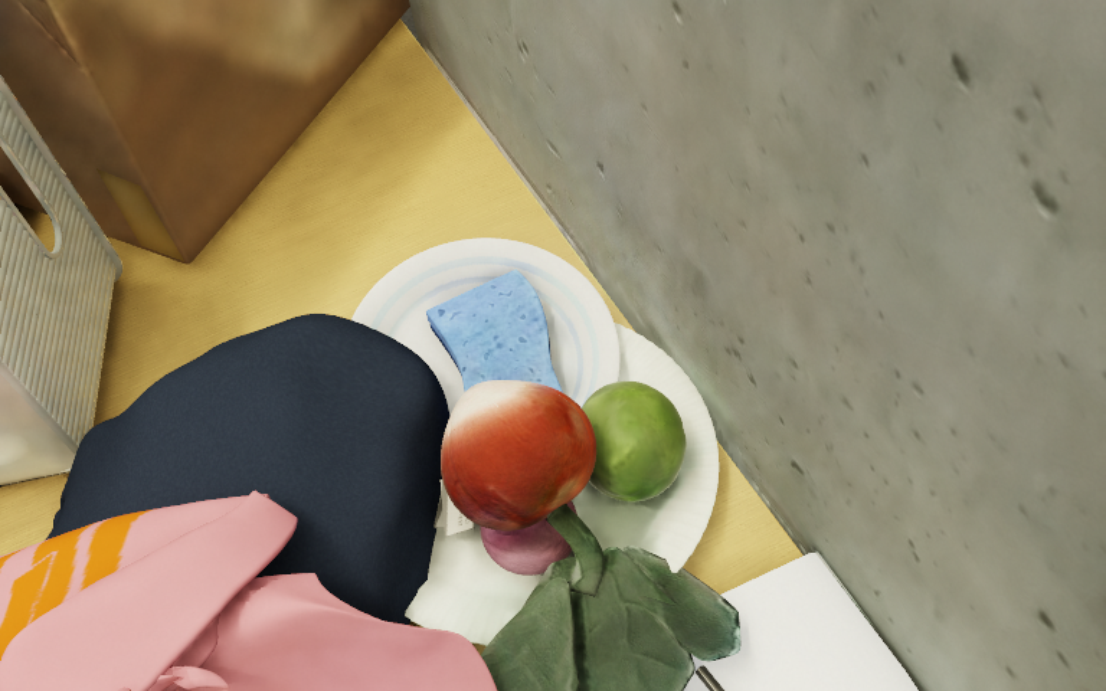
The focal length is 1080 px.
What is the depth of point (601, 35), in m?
0.548
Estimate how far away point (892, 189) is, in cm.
37.0
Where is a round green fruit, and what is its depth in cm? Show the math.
Position in the image: (624, 454)
Opposite edges: (630, 381), (641, 500)
Size in pixels = √((641 - 630)² + (500 - 381)²) = 120 px
Real size ≈ 6.6 cm
Distance from the camera = focal length × real size / size in pixels = 1080 × 6.6 / 120 = 59.4 cm
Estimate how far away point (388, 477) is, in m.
0.575
